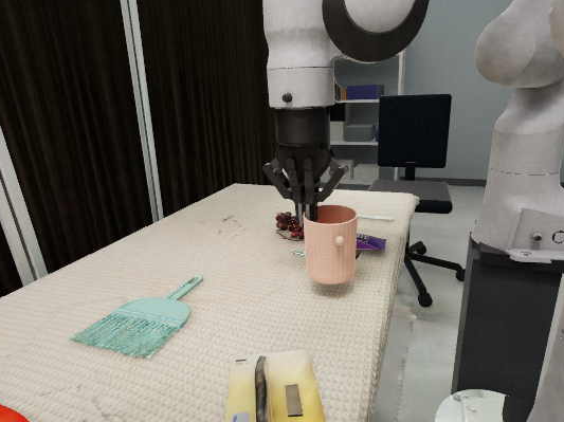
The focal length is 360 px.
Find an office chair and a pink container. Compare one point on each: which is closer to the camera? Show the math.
Office chair: at (414, 127), depth ≈ 215.9 cm
Pink container: at (321, 240), depth ≈ 49.3 cm
Depths: 49.3 < 215.9
Closer: pink container
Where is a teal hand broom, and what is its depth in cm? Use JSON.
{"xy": [155, 317], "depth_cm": 48.9}
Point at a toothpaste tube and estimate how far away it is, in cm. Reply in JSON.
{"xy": [362, 240], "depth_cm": 67.9}
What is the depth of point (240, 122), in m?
1.404
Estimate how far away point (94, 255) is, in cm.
70.9
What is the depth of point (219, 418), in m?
0.343
